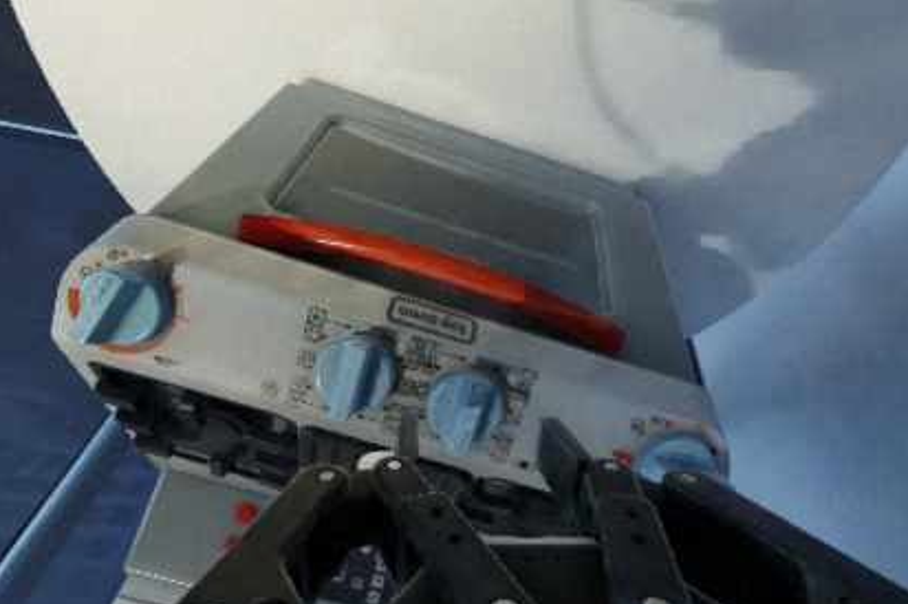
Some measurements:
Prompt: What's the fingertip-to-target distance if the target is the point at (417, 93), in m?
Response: Approximately 0.396 meters.

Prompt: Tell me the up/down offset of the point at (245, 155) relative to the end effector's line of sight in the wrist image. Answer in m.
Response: Up 0.138 meters.

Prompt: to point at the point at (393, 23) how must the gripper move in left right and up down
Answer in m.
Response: Left 0.036 meters, up 0.270 meters.

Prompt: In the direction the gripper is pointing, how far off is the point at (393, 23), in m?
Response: Approximately 0.298 meters.

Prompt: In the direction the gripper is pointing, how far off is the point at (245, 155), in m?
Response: Approximately 0.188 meters.

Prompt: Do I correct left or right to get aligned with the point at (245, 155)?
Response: Left.

